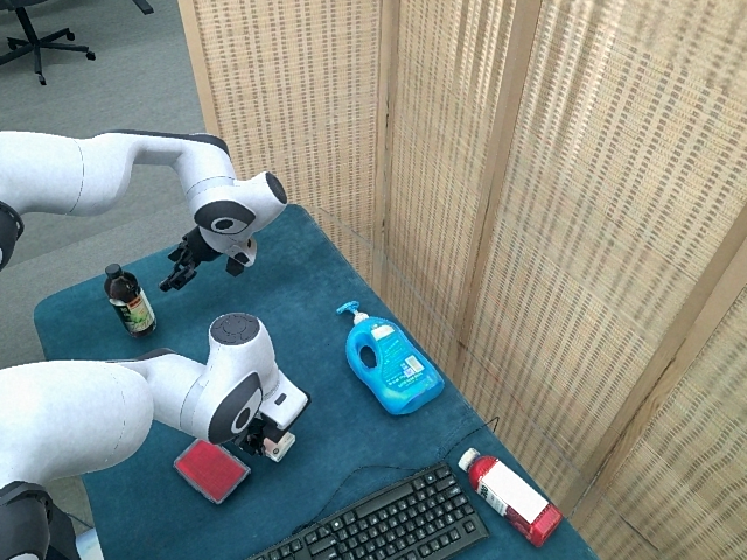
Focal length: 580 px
Compute the real length of the blue pump bottle at x=402, y=385. [cm] A rough figure will do.
=> 22
Could you tell me the width of the red juice bottle at x=526, y=504? [cm] A rough figure will do.
=> 7
Is the width of the blue pump bottle at x=402, y=385 above 8 cm? True or false?
=> true
